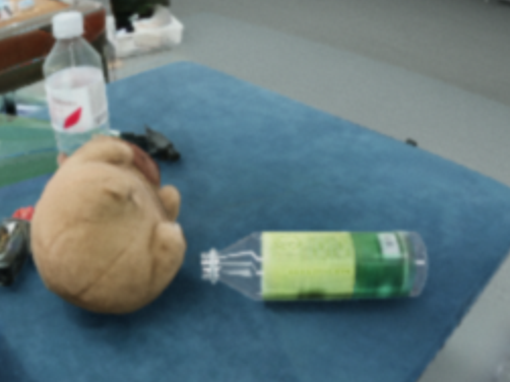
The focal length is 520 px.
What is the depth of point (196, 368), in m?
0.413
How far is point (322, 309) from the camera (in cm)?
48.0
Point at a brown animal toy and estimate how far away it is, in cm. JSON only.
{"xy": [129, 230], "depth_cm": 39.9}
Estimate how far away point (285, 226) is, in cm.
58.1
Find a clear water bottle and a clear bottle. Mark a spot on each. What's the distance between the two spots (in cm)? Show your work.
Clear water bottle: pixel (84, 104), depth ≈ 51.0 cm
Clear bottle: pixel (403, 261), depth ≈ 46.3 cm
Difference across the image ≈ 35.4 cm
Depth difference = 51.0 - 46.3 = 4.7 cm
Distance = √(difference across the image² + depth difference²) = √(35.4² + 4.7²) = 35.7 cm
